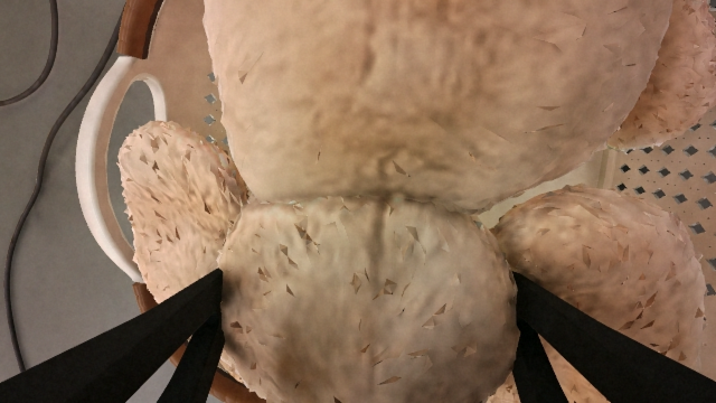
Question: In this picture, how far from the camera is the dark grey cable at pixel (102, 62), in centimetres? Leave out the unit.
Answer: 31.3

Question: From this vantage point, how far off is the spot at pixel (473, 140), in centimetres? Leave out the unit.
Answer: 7.5

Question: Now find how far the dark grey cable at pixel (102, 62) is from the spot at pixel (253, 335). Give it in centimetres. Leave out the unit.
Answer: 34.7

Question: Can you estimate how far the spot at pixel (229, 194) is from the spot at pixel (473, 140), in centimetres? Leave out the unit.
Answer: 7.5

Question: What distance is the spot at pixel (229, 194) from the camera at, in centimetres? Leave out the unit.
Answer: 10.7

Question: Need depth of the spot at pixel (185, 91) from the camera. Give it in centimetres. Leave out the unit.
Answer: 18.7

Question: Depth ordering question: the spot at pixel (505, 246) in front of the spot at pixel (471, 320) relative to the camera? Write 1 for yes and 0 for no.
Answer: 0

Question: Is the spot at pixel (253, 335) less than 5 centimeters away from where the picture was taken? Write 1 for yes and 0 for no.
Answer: 0

